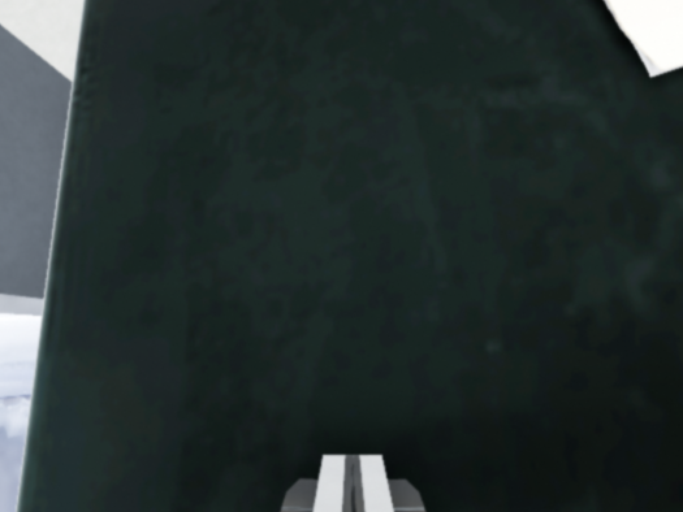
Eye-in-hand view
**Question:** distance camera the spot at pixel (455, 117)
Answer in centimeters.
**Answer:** 12.2 centimeters

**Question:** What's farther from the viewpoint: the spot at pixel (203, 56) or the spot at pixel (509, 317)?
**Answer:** the spot at pixel (203, 56)

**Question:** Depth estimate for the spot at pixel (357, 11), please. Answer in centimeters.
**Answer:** 13.5 centimeters

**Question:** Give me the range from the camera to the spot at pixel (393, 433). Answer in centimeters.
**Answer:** 10.5 centimeters

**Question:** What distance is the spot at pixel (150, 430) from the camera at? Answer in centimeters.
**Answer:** 11.4 centimeters

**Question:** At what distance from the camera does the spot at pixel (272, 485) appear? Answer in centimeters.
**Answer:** 10.7 centimeters

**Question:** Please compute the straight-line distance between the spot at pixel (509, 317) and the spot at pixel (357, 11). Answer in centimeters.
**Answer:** 11.2 centimeters

